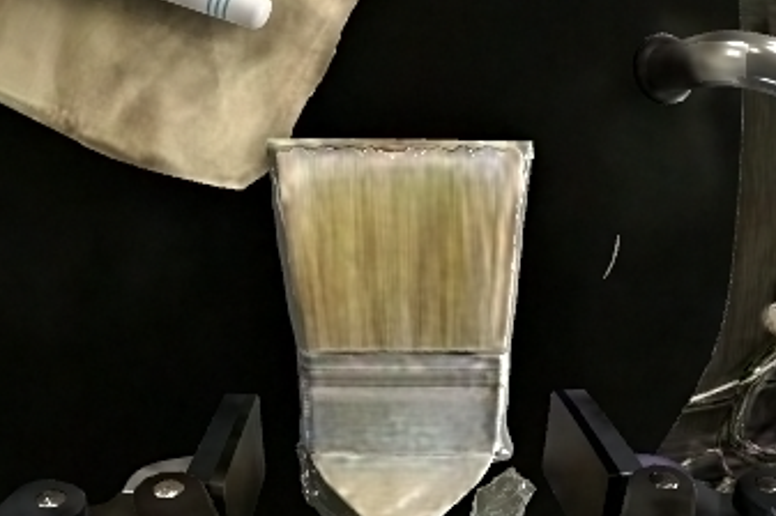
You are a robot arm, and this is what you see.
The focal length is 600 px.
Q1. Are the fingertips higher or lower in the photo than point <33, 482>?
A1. higher

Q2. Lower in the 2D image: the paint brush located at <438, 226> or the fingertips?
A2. the fingertips

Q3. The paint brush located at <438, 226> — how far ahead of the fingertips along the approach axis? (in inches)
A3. 0.4 in

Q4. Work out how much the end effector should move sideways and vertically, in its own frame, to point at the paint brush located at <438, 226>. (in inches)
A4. right: 0.3 in and up: 1.8 in

